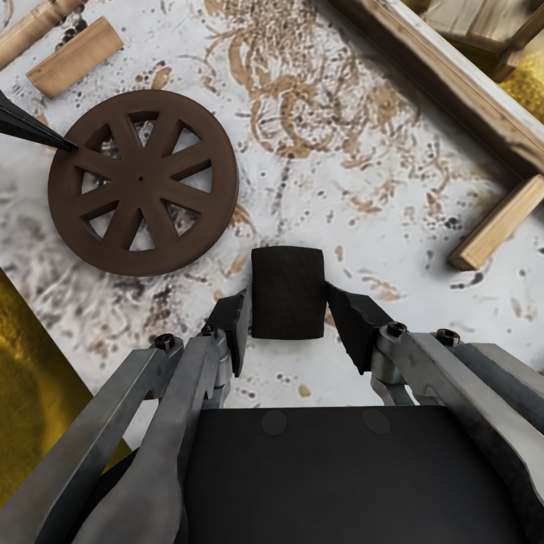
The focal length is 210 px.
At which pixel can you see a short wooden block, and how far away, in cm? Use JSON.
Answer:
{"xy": [96, 39], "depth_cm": 14.6}

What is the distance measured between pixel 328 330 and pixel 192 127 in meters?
0.16

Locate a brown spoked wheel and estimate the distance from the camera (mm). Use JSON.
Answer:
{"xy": [139, 197], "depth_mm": 136}

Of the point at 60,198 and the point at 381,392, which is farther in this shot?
the point at 60,198

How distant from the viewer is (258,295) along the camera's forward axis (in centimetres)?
12.3

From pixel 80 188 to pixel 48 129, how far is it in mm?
34

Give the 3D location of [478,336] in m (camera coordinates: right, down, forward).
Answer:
(0.128, 0.040, 0.128)

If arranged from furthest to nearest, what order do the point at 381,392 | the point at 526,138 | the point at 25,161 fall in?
the point at 25,161 → the point at 526,138 → the point at 381,392

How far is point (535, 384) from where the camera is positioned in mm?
39

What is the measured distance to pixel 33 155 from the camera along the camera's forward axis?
152mm

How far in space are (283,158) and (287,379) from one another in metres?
0.15

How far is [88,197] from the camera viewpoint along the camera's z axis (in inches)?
5.43

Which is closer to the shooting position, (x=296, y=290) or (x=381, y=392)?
(x=381, y=392)

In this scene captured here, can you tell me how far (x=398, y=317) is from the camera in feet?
0.43

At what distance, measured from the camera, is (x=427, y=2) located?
161 mm

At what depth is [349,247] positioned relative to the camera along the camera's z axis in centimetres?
13.6

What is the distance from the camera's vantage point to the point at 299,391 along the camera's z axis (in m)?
0.13

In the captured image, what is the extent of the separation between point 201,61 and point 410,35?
143 mm

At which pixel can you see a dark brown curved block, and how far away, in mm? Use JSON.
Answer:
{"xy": [300, 292], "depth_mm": 123}

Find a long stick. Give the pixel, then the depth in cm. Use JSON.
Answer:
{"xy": [477, 105], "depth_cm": 12.9}

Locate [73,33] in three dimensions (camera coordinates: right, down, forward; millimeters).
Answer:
(-154, -185, 160)
